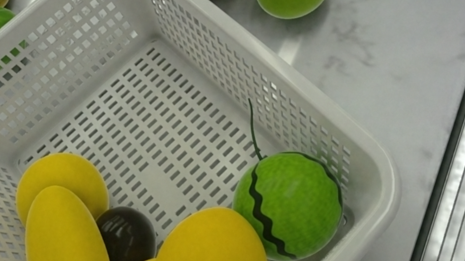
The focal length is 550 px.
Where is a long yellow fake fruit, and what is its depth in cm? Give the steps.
Position in the image: (67, 248)
Edge pixels: (25, 252), (103, 241)
Size in pixels = sqrt((103 - 25)**2 + (252 - 241)**2) = 79 px
Physical size ~ 5.2 cm
Depth = focal length * physical size / size in pixels = 550 * 5.2 / 79 = 36.2 cm
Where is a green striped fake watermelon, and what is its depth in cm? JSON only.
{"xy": [294, 227], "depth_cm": 35.8}
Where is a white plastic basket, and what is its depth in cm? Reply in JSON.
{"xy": [370, 199], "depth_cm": 36.0}
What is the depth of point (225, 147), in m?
0.481
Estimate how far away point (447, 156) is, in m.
0.510
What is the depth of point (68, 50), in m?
0.521
